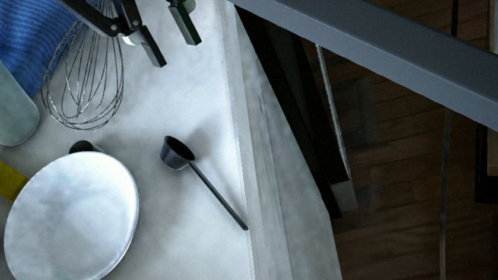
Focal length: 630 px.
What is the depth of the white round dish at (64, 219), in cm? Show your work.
True size: about 13.8 cm
Edge pixels: (16, 279), (126, 168)
Size in the image = sqrt((126 - 16)^2 + (279 - 168)^2) = 156 px
Distance = focal length * true size / size in the image = 630 * 13.8 / 156 = 55.7 cm
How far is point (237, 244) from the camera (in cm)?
53.5
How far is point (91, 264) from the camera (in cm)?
57.0
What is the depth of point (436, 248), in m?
1.373
